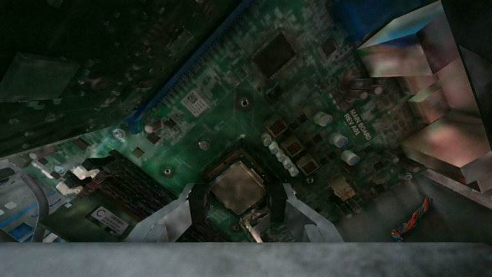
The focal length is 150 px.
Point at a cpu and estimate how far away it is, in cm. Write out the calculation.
Position in the image: (251, 190)
Opposite edges: (220, 203), (259, 171)
Span in the image = sqrt((259 - 220)^2 + (203 - 171)^2) = 50 px
Real span: about 3.7 cm
Distance from the camera = focal length * real span / span in the image = 150 * 3.7 / 50 = 11.1 cm
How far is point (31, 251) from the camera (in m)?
0.051
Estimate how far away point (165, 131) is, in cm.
10.0
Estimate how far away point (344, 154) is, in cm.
10.3
